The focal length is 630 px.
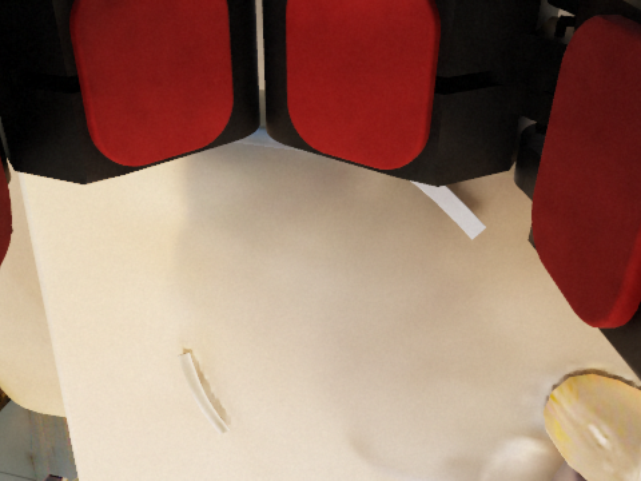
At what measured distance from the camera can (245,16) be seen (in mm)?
124

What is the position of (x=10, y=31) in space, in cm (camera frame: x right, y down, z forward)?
(-5.2, -3.5, 10.4)

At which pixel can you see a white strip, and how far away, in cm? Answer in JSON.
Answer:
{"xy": [445, 201], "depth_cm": 15.3}

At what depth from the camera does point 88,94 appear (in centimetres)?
10.6

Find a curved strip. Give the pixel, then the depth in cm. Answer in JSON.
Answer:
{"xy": [208, 409], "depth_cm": 20.7}

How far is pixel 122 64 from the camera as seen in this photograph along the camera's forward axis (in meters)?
0.108

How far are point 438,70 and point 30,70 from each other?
0.069 m

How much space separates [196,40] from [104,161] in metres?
0.028

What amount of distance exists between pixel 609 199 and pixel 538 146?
4.5cm

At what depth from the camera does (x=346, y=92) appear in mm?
115

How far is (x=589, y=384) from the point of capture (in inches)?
6.77

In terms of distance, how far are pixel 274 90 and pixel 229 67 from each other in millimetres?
11

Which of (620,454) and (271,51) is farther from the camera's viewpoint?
(620,454)

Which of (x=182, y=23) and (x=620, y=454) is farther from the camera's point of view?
(x=620, y=454)

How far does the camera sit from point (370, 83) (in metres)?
0.111

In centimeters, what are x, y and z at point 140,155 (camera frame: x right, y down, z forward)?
(-3.4, -1.6, 11.7)

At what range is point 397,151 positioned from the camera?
0.114 meters

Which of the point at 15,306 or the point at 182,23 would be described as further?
the point at 15,306

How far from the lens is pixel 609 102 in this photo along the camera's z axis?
7.2cm
